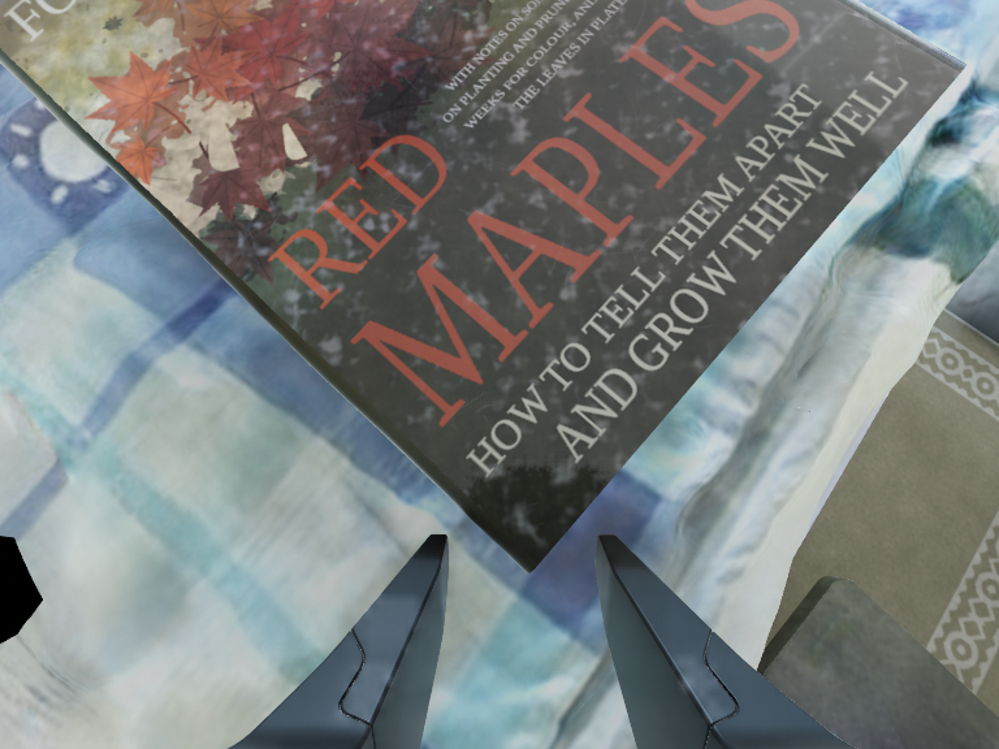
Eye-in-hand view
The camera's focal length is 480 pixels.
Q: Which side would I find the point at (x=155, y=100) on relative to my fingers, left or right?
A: For the point at (x=155, y=100), it's left.
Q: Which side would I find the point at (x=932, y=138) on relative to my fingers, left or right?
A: For the point at (x=932, y=138), it's right.
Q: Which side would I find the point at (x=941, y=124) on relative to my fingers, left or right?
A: For the point at (x=941, y=124), it's right.
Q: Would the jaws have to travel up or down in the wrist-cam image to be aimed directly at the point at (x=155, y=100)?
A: Up, as the camera sees it.
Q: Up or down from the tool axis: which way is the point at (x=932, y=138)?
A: The gripper should go up.
